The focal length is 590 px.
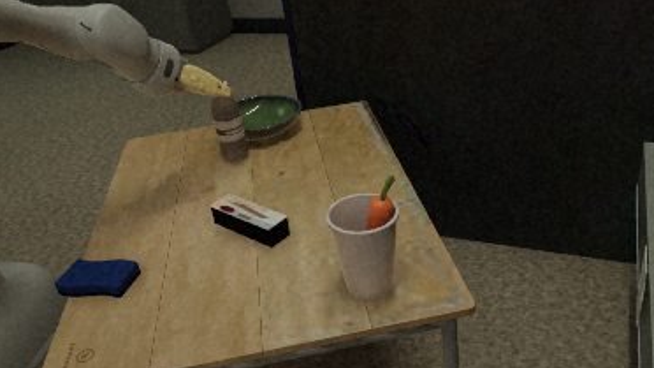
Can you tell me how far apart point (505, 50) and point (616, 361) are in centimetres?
74.3

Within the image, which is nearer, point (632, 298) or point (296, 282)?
point (296, 282)

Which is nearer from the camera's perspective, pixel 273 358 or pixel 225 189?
pixel 273 358

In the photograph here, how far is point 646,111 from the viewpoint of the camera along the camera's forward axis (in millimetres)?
1302

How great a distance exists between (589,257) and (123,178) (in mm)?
1195

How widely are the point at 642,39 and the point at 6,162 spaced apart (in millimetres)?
2452

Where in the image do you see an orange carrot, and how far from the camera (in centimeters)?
(378,213), 80.4 centimeters

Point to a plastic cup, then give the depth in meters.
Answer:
[366,266], 0.810 meters

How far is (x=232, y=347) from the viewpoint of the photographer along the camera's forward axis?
80.3 cm

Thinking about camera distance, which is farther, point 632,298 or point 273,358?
point 632,298

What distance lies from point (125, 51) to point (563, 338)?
43.07 inches

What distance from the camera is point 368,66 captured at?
5.040ft

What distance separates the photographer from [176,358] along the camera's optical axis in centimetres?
80.0

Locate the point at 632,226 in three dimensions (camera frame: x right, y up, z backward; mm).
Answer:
(778, -108, -1453)

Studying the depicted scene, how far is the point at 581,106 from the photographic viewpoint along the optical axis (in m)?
1.357

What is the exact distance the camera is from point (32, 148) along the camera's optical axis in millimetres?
2669

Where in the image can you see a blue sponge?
[104, 282]

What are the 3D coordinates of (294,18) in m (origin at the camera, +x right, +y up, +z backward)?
(-0.084, 0.436, -1.556)

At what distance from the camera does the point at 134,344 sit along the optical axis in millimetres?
835

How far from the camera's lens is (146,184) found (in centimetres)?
125.2
